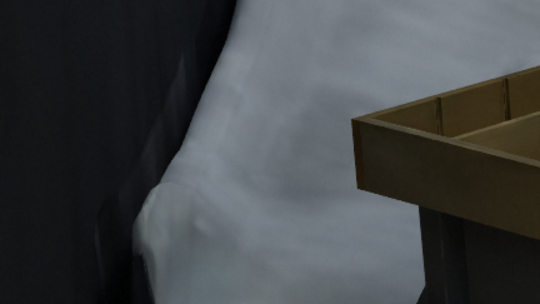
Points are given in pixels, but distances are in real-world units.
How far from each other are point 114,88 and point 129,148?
5.9cm

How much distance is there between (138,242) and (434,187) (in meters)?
0.232

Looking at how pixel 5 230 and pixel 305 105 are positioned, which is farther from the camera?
pixel 305 105

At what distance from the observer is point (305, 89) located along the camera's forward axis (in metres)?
2.667

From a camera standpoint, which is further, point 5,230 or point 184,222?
point 184,222

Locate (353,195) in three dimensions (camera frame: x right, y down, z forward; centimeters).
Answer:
(5.7, 3.0, 245.5)

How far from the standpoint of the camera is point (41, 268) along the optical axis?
6.772 feet

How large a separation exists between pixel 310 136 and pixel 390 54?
23.5 cm

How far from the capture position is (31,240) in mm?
2040

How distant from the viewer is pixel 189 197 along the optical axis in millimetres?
2281

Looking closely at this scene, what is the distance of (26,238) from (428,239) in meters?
0.258

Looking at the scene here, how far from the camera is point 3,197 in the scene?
196.8 centimetres

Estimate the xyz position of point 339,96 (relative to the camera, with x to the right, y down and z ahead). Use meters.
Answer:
(0.051, -0.041, 2.664)

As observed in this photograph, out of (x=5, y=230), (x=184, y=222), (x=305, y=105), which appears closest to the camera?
(x=5, y=230)

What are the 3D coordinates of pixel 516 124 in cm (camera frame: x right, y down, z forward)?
(14.2, -1.6, 207.5)

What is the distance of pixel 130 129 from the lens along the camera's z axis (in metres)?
2.390

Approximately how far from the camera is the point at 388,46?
2796 mm

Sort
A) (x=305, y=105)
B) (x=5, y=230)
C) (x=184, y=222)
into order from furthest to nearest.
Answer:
1. (x=305, y=105)
2. (x=184, y=222)
3. (x=5, y=230)

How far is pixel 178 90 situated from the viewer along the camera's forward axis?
8.535 feet

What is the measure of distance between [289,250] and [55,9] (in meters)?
0.258

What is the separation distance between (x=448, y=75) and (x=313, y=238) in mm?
443

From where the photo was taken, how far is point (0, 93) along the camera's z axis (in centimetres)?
197.6
